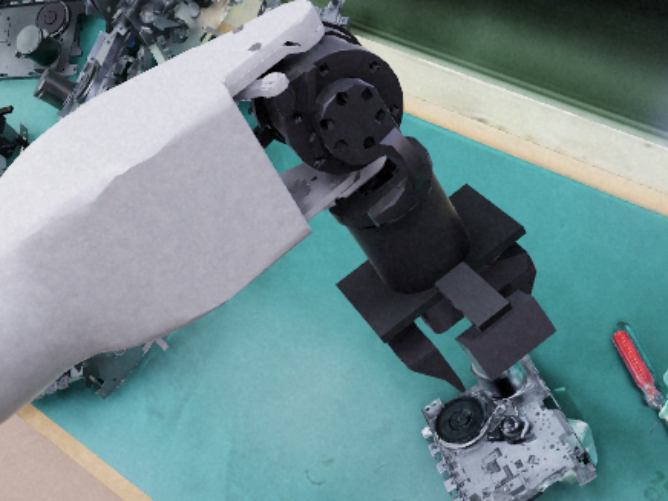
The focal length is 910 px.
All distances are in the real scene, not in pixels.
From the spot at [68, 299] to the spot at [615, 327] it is 37 cm.
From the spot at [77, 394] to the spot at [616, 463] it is 44 cm.
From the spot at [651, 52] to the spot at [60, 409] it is 56 cm.
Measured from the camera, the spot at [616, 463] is 58 cm away.
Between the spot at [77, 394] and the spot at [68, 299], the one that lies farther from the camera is the spot at [77, 394].
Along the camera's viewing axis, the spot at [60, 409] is 77 cm out.
